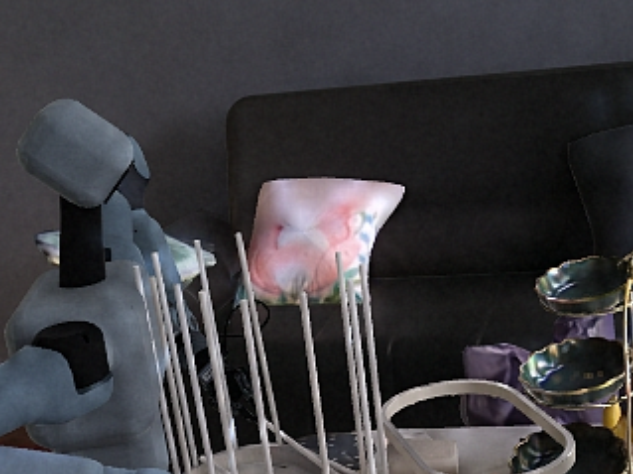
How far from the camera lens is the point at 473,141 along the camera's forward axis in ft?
10.345

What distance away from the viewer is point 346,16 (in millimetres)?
3501

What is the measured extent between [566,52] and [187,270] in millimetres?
1306

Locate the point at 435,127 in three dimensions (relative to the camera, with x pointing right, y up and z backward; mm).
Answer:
(333, 304, -3187)

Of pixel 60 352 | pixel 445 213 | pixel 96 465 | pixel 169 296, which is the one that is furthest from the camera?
pixel 445 213

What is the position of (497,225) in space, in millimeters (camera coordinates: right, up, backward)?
(497, 33, -3123)

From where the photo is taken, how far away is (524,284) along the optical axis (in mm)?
2982

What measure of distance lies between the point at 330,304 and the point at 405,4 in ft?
3.278

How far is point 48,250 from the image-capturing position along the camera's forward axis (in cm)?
281.6

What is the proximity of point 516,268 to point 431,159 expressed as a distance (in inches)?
15.21

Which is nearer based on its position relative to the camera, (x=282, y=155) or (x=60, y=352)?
(x=60, y=352)

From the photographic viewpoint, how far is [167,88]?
12.221 ft

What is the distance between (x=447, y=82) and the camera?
3.212 m

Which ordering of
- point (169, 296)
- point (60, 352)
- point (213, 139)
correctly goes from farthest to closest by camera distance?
point (213, 139) → point (169, 296) → point (60, 352)

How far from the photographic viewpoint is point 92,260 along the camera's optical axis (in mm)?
1801

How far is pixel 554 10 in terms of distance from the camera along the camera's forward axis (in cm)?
332.2

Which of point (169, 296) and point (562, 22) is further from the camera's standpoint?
point (562, 22)

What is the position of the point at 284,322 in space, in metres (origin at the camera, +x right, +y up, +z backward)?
(-0.080, -0.218, -2.915)

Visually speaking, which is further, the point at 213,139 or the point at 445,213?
the point at 213,139

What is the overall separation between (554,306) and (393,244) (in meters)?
1.640

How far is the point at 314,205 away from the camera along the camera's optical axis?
10.177 feet

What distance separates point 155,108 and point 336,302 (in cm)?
111.5

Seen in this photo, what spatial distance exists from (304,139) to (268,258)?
44.1 cm
